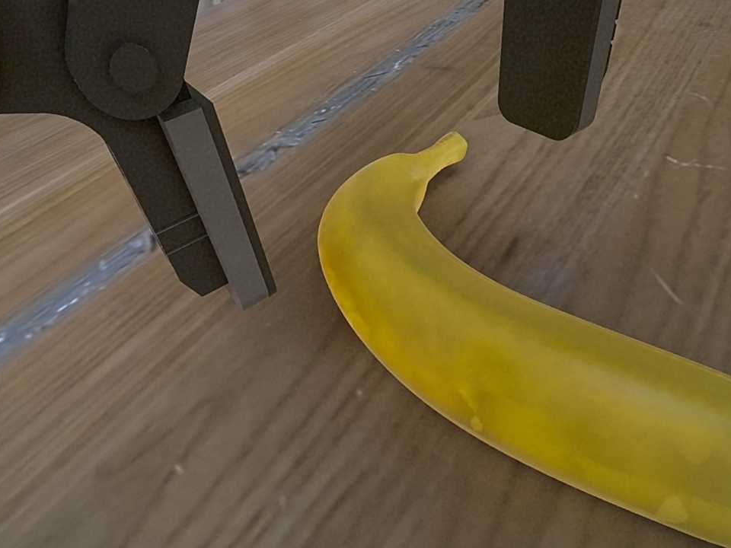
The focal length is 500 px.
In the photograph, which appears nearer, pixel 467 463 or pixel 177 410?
pixel 467 463

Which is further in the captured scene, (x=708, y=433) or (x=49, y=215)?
(x=49, y=215)

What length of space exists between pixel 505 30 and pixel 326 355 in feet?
0.324

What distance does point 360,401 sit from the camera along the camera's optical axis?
140 millimetres

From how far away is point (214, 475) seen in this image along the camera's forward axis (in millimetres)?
128

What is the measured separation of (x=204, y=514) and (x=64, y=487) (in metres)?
0.043

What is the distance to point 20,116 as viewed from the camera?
1.116 ft

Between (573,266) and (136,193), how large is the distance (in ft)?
0.469

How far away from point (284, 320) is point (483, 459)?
0.076 meters

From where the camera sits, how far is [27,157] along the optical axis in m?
0.288

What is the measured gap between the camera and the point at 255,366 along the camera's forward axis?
0.153 m

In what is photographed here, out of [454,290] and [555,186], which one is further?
[555,186]

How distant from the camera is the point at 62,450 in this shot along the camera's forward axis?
138 mm

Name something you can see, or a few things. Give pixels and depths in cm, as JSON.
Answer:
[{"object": "banana", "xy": [709, 427], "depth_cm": 9.0}]

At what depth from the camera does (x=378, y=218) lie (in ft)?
0.469

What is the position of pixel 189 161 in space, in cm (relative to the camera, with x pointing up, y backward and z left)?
(1.5, -6.4, 2.3)

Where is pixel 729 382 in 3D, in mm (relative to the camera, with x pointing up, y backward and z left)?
(-21, -99, -69)

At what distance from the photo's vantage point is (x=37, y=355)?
6.56 inches
